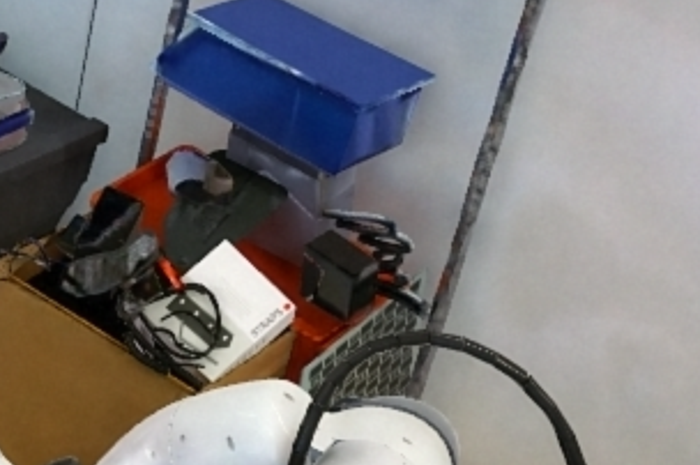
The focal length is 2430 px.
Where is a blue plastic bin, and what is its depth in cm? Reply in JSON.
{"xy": [263, 90], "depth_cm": 312.5}
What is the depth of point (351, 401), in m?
2.139
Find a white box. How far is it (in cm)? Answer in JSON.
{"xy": [263, 309], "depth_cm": 304.9}
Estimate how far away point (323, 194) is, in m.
3.201
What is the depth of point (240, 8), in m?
3.228
